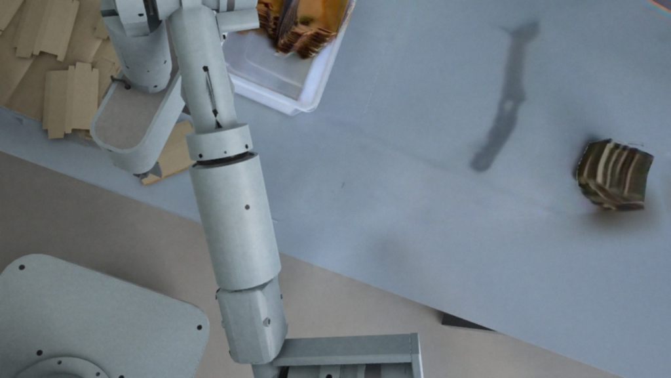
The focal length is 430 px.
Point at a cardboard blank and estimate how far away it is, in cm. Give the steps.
Location: (67, 109)
Edges: (69, 133), (72, 65)
Size in pixels = sqrt((72 - 69)^2 + (133 - 65)^2) = 68 px
Real size ≈ 12.4 cm
Distance = focal length * real size / size in pixels = 430 * 12.4 / 68 = 78.4 cm
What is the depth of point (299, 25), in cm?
80.3
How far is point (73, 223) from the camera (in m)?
1.38
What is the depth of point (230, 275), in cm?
32.7
